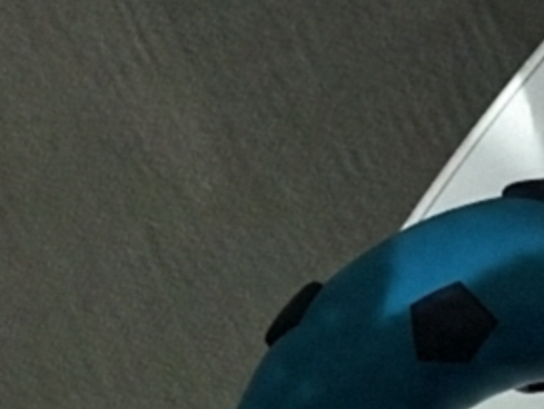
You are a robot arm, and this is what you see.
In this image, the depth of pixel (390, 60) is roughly 4.3 ft.
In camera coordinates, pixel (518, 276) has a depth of 0.4 ft.
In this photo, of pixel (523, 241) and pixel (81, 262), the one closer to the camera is pixel (523, 241).
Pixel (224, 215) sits 4.5 ft from the camera.
